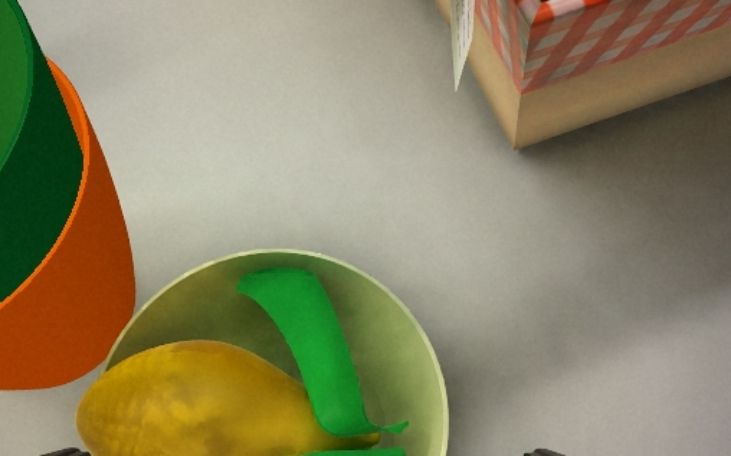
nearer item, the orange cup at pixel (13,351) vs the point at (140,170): the orange cup at pixel (13,351)
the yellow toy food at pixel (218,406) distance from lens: 16.4cm
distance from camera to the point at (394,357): 20.4cm
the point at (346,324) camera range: 21.2cm
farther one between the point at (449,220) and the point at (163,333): the point at (449,220)
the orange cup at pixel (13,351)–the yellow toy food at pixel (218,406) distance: 4.6cm
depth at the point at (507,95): 21.2cm
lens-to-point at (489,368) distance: 22.2cm
